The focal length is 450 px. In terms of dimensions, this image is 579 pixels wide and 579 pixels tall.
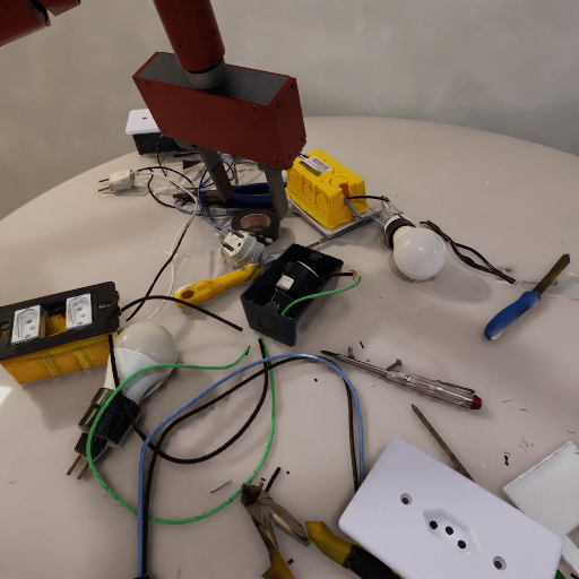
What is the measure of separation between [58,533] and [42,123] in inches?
38.98

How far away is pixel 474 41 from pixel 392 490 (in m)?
0.795

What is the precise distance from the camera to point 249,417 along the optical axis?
40.8 cm

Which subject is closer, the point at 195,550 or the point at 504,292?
the point at 195,550

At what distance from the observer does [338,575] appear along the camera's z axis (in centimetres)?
31.7

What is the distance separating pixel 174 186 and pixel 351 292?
0.349 metres

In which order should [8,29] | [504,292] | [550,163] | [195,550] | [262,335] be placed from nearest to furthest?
[8,29]
[195,550]
[262,335]
[504,292]
[550,163]

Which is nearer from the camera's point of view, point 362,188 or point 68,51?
point 362,188

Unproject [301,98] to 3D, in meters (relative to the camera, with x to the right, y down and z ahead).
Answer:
(0.024, -0.386, 0.909)

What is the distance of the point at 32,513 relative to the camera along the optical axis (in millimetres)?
350

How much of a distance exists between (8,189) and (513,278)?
124.0 centimetres

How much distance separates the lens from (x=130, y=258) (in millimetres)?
574

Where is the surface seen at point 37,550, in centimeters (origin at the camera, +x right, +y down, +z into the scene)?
(-18.6, 19.2, 33.2)

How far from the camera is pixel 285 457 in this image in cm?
38.0

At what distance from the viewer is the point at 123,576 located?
0.319 metres

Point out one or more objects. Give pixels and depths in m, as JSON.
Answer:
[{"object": "white bulb", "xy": [400, 232], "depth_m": 0.541}, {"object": "white wall socket", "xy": [417, 491], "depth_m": 0.302}, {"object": "green screwdriver", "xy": [466, 475], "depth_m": 0.355}, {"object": "upturned yellow box", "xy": [328, 184], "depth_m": 0.570}, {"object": "clear tester screwdriver", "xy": [465, 400], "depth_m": 0.403}]

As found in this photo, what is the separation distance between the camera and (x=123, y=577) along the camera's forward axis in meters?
0.318

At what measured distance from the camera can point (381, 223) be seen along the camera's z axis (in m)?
0.609
